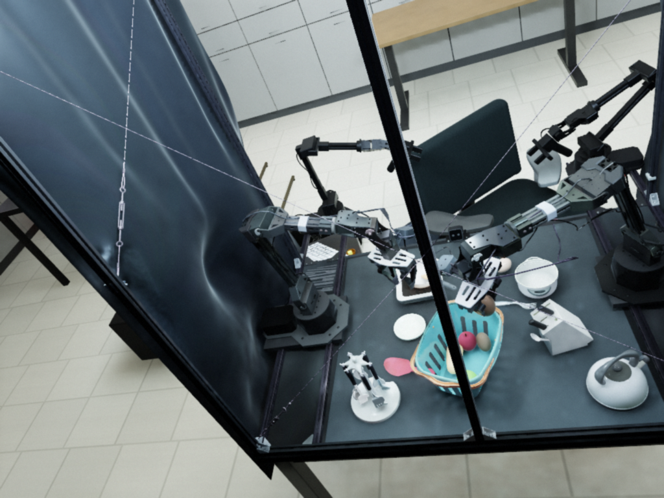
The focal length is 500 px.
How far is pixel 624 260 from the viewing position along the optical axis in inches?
51.55

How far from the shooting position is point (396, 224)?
124.05 inches

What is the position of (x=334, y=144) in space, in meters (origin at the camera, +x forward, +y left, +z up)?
(1.811, -0.008, 0.381)

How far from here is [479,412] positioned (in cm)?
125.4

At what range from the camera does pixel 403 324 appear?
154.2cm

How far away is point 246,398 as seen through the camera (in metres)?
1.402

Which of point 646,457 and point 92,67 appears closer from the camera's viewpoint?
point 92,67

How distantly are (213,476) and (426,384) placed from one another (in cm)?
136.9

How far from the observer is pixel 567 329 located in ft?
4.054

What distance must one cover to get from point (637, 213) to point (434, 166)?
3.083 feet

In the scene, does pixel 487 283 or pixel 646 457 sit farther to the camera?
pixel 646 457

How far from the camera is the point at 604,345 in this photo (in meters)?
1.275

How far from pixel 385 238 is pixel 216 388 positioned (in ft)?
1.894

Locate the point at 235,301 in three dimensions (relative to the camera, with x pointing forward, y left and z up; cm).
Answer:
(153.1, 29.6, -16.2)

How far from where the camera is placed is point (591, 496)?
170.7 cm

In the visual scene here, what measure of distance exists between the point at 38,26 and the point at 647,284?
1.503 m

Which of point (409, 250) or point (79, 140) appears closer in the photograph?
point (79, 140)

